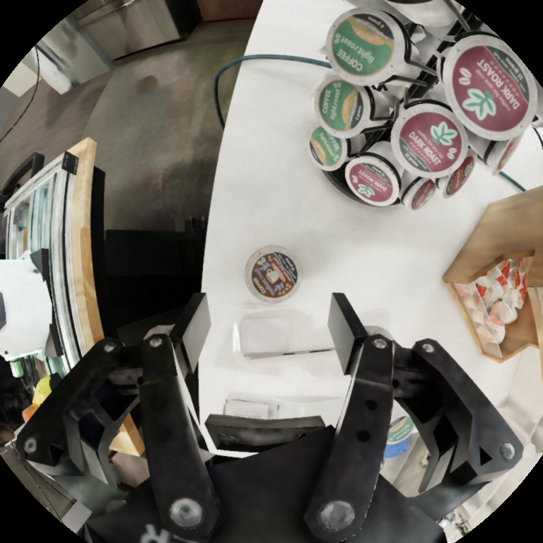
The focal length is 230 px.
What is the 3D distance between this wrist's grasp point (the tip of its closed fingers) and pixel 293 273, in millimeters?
77

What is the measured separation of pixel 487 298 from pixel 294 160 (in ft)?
1.007

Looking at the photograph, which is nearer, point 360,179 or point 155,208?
point 360,179

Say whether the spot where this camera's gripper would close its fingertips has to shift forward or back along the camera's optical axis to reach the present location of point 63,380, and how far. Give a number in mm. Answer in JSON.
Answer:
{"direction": "back", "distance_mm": 76}

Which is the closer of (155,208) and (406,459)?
(406,459)

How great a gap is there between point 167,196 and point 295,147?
110.2cm

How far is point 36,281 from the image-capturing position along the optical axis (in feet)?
0.671

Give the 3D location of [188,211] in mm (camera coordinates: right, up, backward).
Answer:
(-442, 322, -1117)

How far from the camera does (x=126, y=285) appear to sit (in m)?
0.459

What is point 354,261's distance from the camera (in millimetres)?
238

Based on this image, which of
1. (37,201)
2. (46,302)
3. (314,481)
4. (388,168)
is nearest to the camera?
(314,481)

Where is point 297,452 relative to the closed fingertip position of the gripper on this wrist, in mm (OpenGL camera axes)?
(8, -24, 81)

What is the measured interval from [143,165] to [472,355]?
5.317 feet

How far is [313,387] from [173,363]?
22.2 cm

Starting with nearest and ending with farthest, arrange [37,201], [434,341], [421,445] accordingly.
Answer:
[434,341] < [37,201] < [421,445]

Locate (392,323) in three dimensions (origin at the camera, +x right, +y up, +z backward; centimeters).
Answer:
(14.4, -6.2, -23.6)

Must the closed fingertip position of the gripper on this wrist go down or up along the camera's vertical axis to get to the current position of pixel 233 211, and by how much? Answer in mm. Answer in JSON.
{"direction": "up", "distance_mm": 83}

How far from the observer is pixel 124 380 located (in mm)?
64

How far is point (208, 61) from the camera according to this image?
44.41 inches

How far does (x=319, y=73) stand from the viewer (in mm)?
241

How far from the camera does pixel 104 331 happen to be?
1.125ft

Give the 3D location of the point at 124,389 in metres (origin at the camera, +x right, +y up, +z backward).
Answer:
(-0.057, -0.046, -0.065)

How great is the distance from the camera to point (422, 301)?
0.235m

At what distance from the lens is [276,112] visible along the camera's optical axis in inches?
9.49

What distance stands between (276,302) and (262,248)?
4.8 centimetres

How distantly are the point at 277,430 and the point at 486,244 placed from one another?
0.304 m

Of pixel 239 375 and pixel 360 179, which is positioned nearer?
pixel 360 179
